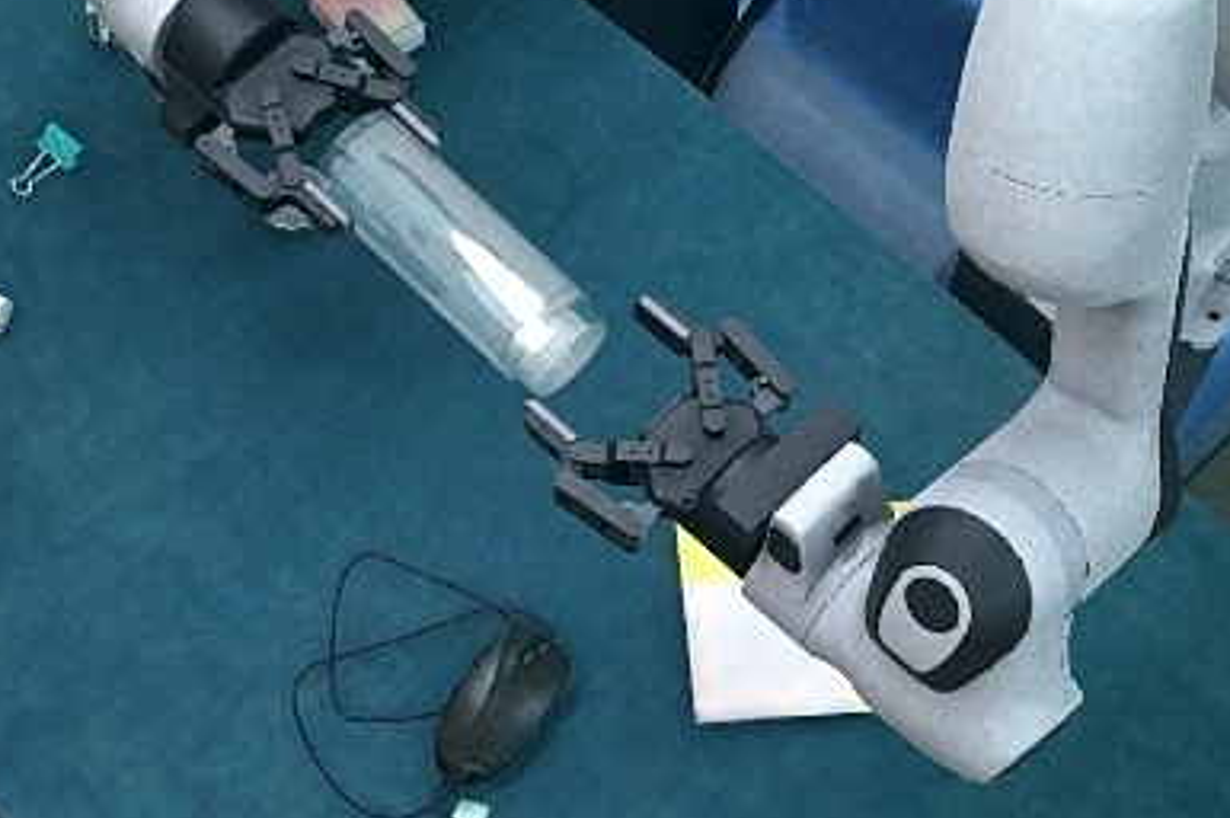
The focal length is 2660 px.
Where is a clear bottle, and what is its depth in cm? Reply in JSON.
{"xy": [557, 324], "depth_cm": 152.9}
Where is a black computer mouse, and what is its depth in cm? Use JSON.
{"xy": [496, 682], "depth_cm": 166.9}
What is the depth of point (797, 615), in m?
1.448
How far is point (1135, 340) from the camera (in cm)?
133.9
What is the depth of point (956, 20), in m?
1.894
